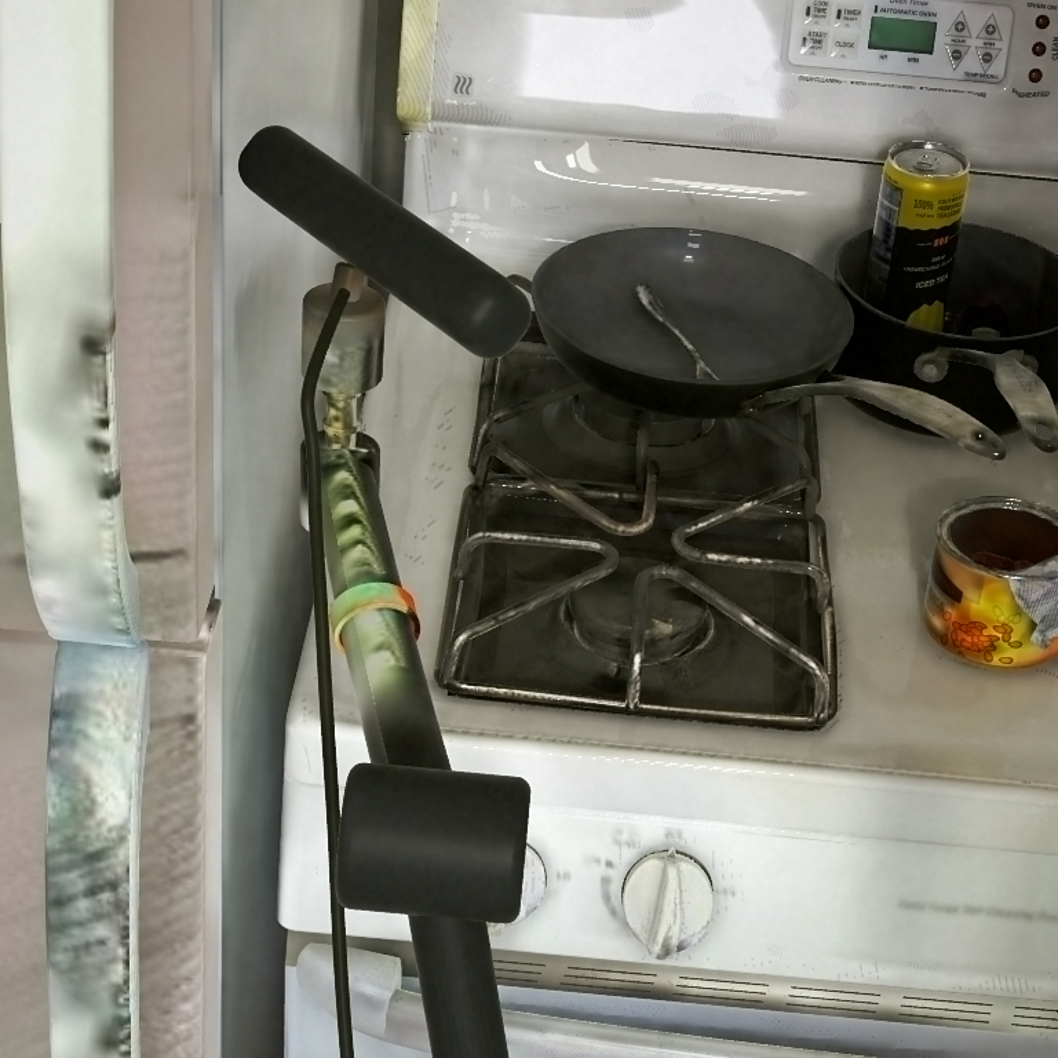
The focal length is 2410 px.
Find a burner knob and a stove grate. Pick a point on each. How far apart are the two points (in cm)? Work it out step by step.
Burner knob: pixel (672, 876), depth ≈ 125.6 cm
Stove grate: pixel (649, 489), depth ≈ 143.0 cm
Gap in the image plane ≈ 20.5 cm
Depth gap = 143.0 - 125.6 = 17.4 cm
Total distance = sqrt(gap in the image plane^2 + depth gap^2) = sqrt(20.5^2 + 17.4^2) = 26.9 cm
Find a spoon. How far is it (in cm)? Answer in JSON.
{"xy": [652, 303], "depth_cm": 159.6}
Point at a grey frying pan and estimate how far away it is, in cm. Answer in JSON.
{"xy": [768, 362], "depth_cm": 155.8}
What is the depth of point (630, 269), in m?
1.615
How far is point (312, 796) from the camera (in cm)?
127.8
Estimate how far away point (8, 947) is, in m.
1.233
